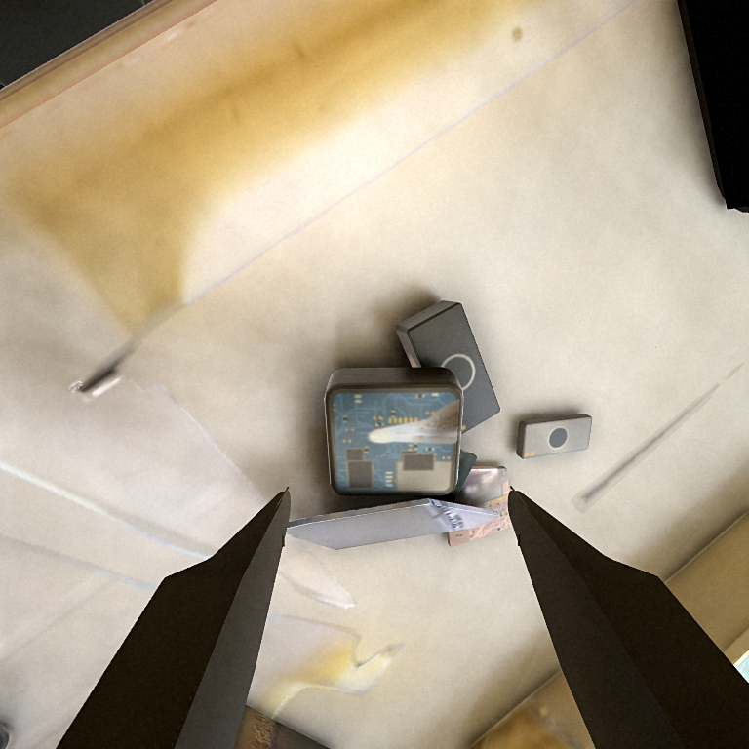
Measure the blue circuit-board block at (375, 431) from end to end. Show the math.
Actual size ≈ 3.9 cm
Edges: (326, 432), (461, 430)
Size in pixels = √((461 − 326)² + (432 − 430)²) = 135 px
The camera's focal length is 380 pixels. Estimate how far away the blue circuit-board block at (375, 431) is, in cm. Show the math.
Depth = focal length × actual size / size in pixels = 380 × 3.9 / 135 = 11.0 cm
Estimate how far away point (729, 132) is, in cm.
13.6
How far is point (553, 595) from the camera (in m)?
0.070
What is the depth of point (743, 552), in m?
0.190
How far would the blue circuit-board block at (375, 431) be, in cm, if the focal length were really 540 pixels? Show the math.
Depth = focal length × actual size / size in pixels = 540 × 3.9 / 135 = 15.6 cm
